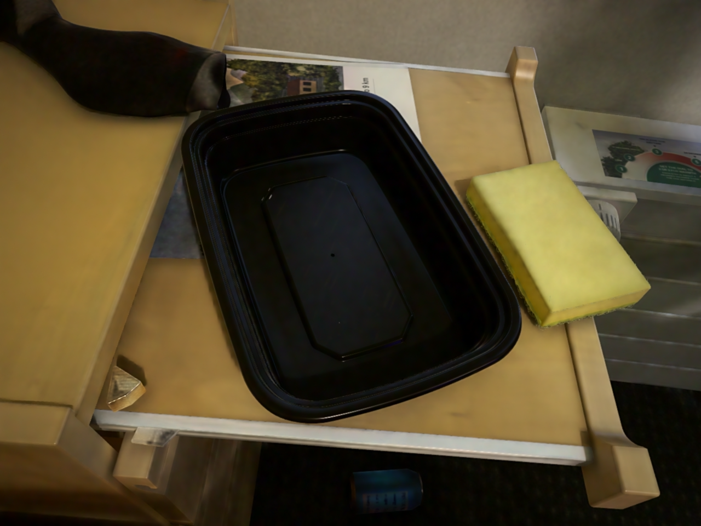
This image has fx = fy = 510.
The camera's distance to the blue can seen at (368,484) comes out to 854 mm.
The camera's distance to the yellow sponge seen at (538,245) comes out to 322 mm.
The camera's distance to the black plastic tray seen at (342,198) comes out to 356 mm.
